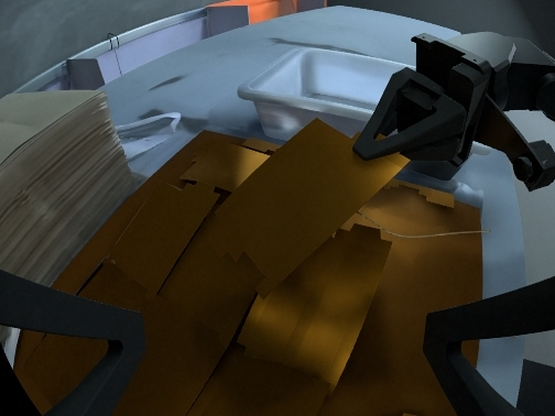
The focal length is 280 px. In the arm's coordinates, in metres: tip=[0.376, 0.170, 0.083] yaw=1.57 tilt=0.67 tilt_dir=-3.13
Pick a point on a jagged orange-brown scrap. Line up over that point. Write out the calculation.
Jagged orange-brown scrap: pixel (426, 192)
Spot straight below the gripper: (286, 385)
Offset right in the picture ≈ 0.170 m
Offset up in the picture ≈ 0.201 m
Picture right, in the arm's axes = (cos(yaw), sin(yaw)) = (cos(1.57), sin(1.57)) = (0.001, 1.000)
Picture up, in the arm's axes = (-sin(yaw), cos(yaw)) = (-1.000, 0.001)
Move = offset right * picture right + offset up * picture up = 0.170 * (0.001, 1.000) + 0.201 * (-1.000, 0.001) = (-0.201, 0.170) m
Goal = tip + move = (0.376, 0.170) + (-0.201, 0.170) = (0.175, 0.340) m
Length of the move = sqrt((-0.201)^2 + 0.170^2) = 0.263 m
Lined up already (within 0.02 m)? 0.263 >= 0.02, so no
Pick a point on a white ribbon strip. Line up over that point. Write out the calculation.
White ribbon strip: pixel (155, 139)
Spot straight below the gripper: (286, 385)
Offset right in the picture ≈ -0.213 m
Offset up in the picture ≈ 0.340 m
Picture right, in the arm's axes = (cos(yaw), sin(yaw)) = (cos(1.57), sin(1.57)) = (0.001, 1.000)
Picture up, in the arm's axes = (-sin(yaw), cos(yaw)) = (-1.000, 0.001)
Move = offset right * picture right + offset up * picture up = -0.213 * (0.001, 1.000) + 0.340 * (-1.000, 0.001) = (-0.340, -0.213) m
Goal = tip + move = (0.376, 0.170) + (-0.340, -0.213) = (0.036, -0.043) m
Length of the move = sqrt((-0.340)^2 + (-0.213)^2) = 0.401 m
Lined up already (within 0.02 m)? 0.401 >= 0.02, so no
